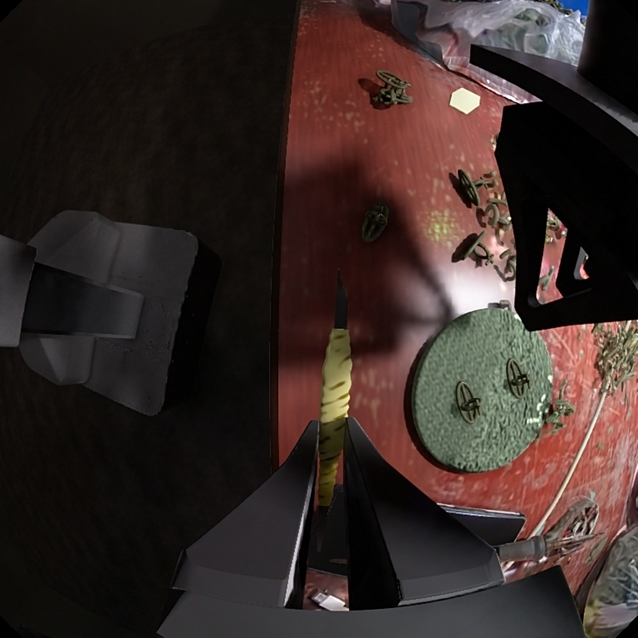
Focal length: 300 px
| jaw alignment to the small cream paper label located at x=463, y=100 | right: 11.8 cm and up: 18.2 cm |
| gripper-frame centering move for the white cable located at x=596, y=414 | right: 23.0 cm and down: 5.9 cm |
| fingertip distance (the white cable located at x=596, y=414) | 24.1 cm |
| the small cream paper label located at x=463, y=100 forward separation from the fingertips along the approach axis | 17.7 cm |
